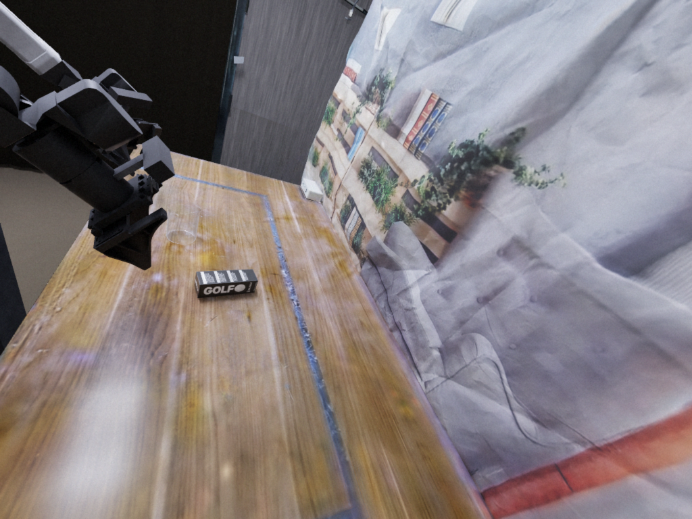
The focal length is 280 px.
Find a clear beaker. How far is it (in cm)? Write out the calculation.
Location: (184, 217)
Edge pixels: (178, 243), (185, 200)
Span in the image = sqrt((185 - 178)**2 + (243 - 200)**2) = 44 px
Real span ~ 11.7 cm
Depth = focal length * real span / span in the image = 280 * 11.7 / 44 = 74.5 cm
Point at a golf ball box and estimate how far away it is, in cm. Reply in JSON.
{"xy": [211, 280], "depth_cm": 61.2}
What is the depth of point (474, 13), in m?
0.625
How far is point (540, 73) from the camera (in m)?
0.490
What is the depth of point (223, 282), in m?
0.623
